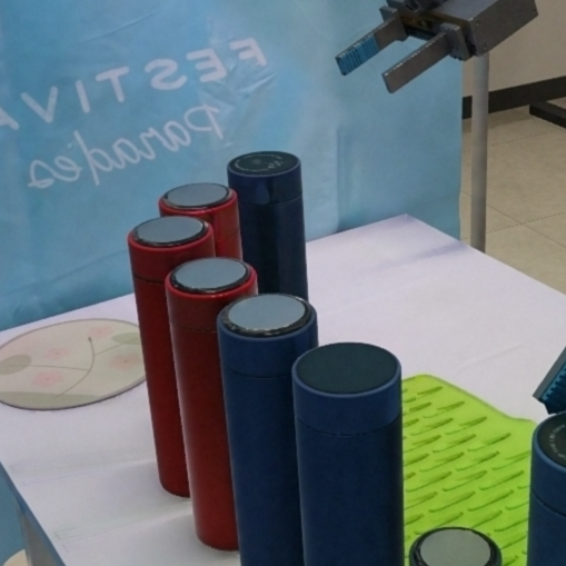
What's the depth to pixel column 266, row 115?
Around 1.27 m.
Estimate how far from the lens pixel column 121, row 280 is.
Around 1.27 m.
Determine the distance from pixel column 266, row 115 to pixel column 185, row 130.
Around 0.10 m.
Is pixel column 2, row 83 out past 3 m from the camera? Answer yes or no.
No.
Please tell me the depth of pixel column 190, row 145 as seen from the camera.
Around 1.24 m.
depth from camera for pixel column 303, row 132
Around 1.30 m.
